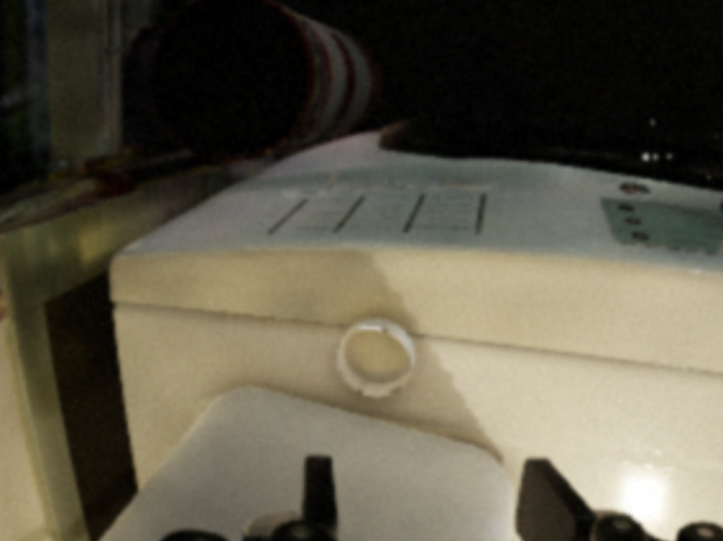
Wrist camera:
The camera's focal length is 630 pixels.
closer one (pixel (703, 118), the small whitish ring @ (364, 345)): the small whitish ring @ (364, 345)
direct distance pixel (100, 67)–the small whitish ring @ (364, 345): 64.2 cm
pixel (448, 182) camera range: 35.7 cm
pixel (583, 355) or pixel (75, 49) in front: pixel (583, 355)
